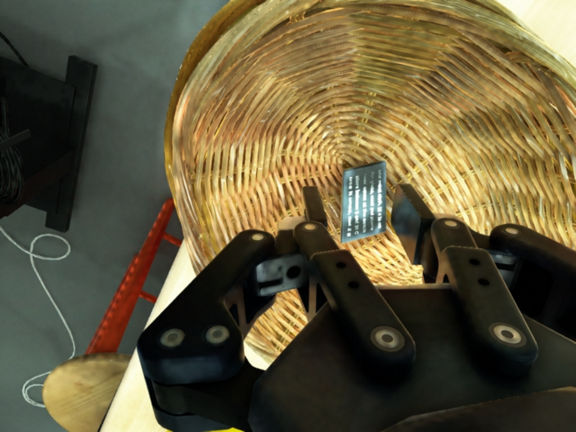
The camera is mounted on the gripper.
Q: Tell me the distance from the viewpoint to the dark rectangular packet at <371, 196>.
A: I'd estimate 174 millimeters.
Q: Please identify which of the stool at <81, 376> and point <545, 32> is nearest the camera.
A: Point <545, 32> is closer to the camera.
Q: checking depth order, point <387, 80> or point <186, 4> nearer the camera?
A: I'd say point <387, 80>.
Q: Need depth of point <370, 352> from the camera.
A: Depth: 73 millimeters.
